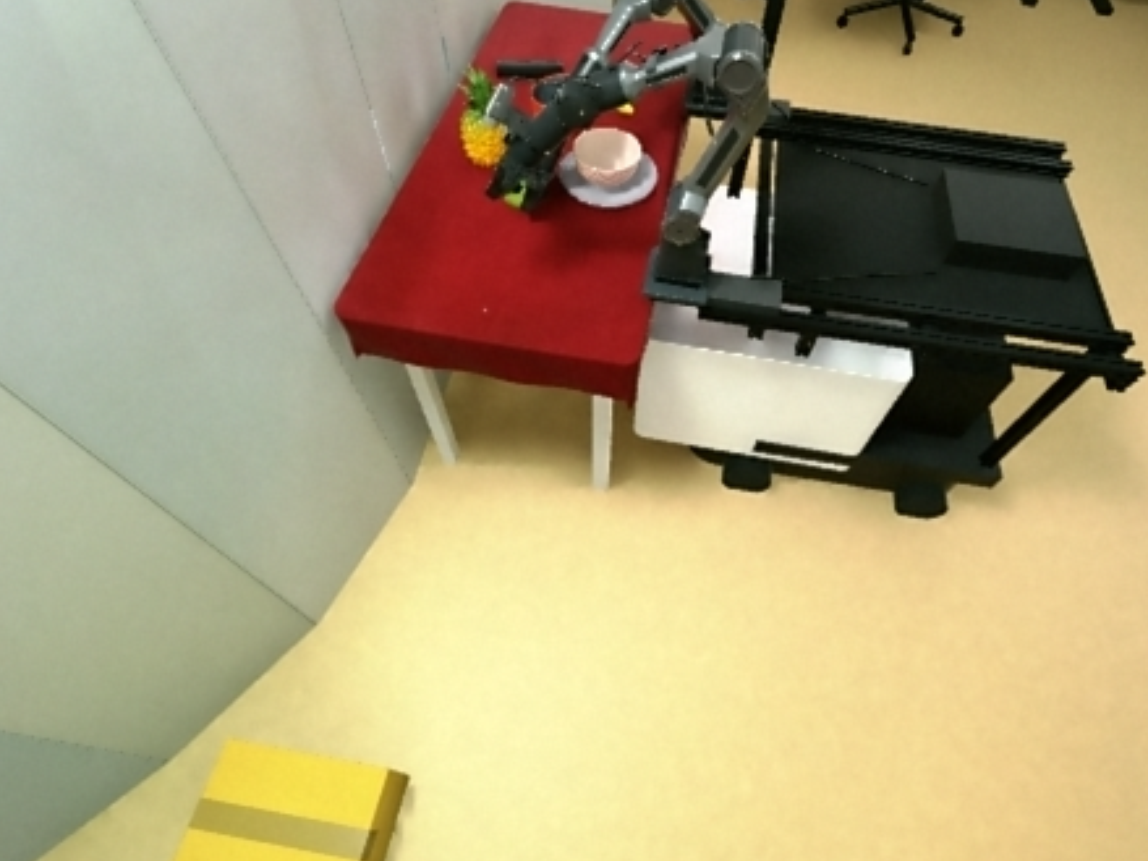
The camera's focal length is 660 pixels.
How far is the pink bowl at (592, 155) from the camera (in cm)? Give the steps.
Physical span ≈ 14.3 cm
Opposite edges: (575, 157), (640, 157)
Span in the image = 640 - 575 = 65 px
Distance from the camera = focal length * physical span / span in the image = 660 * 14.3 / 65 = 145.2 cm
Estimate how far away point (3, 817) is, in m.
1.210
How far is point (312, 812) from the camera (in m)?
1.291
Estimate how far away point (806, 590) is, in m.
1.772
